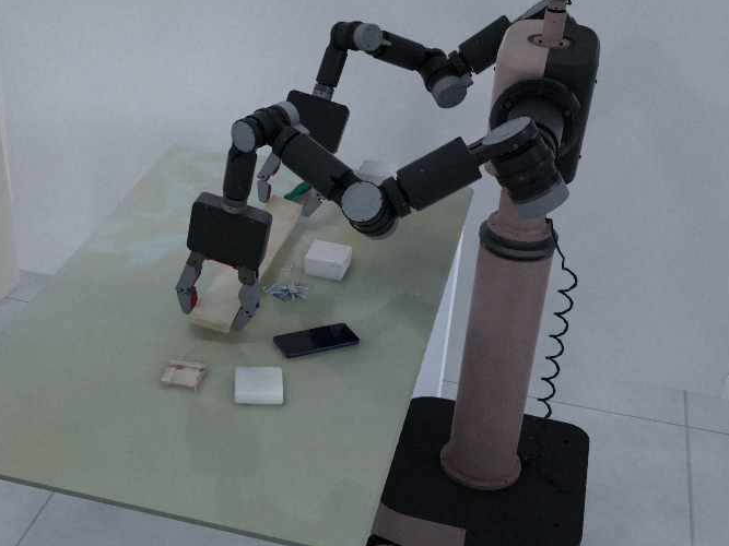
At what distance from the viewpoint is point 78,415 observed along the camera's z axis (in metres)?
2.016

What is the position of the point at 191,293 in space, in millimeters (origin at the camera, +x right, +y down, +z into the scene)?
(-334, 39, 2236)

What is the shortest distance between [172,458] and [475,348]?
88.9 cm

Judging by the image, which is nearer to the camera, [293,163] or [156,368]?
[293,163]

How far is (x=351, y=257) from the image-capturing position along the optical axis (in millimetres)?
2616

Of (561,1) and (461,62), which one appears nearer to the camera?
(561,1)

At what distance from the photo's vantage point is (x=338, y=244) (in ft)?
8.439

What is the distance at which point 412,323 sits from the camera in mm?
2387

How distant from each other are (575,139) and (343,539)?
884 mm

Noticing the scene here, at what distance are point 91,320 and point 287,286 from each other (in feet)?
1.389

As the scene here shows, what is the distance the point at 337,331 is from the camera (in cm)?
231.8

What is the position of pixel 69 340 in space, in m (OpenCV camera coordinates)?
(-0.574, 0.131, 2.224)

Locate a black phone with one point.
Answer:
[306, 345]

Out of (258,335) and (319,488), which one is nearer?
(319,488)

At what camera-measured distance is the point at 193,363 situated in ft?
7.116

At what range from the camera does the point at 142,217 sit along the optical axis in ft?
8.874

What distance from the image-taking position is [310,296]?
96.41 inches

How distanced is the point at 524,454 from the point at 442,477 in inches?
9.19
